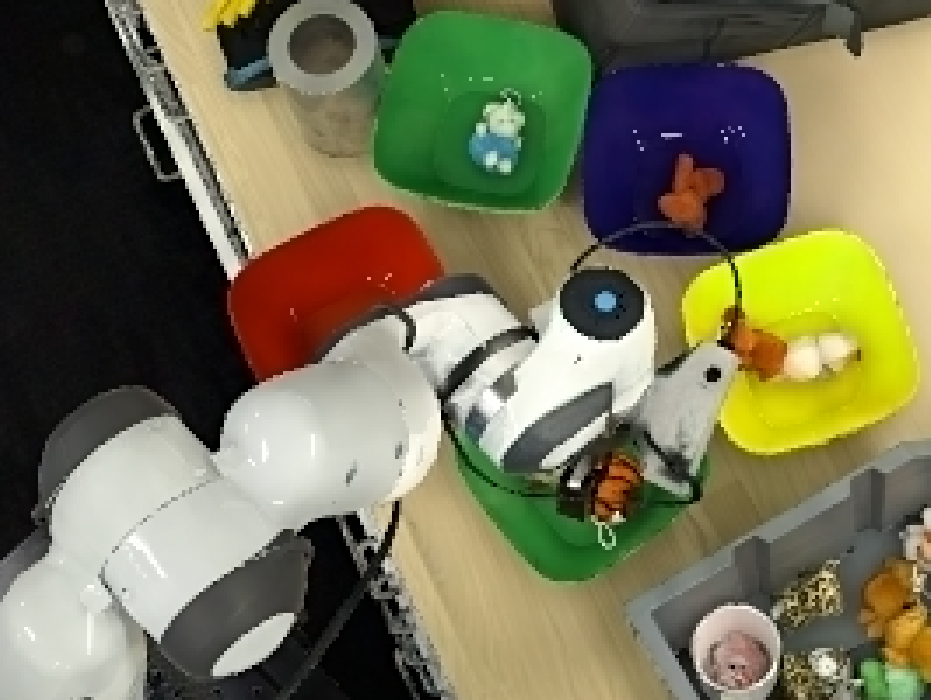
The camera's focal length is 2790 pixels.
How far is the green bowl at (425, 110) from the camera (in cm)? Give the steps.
Physical size: about 19.5 cm
Edges: (381, 92), (580, 131)
Size in the image = sqrt((580 - 381)^2 + (131 - 92)^2) = 203 px
Distance = focal length * physical size / size in the image = 2790 * 19.5 / 203 = 268.0 cm
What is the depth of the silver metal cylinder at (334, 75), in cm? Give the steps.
Physical size: about 10.0 cm
Edges: (283, 93), (384, 59)
Size in the image = sqrt((384 - 283)^2 + (93 - 59)^2) = 107 px
Distance = focal length * physical size / size in the image = 2790 * 10.0 / 107 = 260.7 cm
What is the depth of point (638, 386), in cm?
231.2
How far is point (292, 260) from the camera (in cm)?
263.9
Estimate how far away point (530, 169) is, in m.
2.729
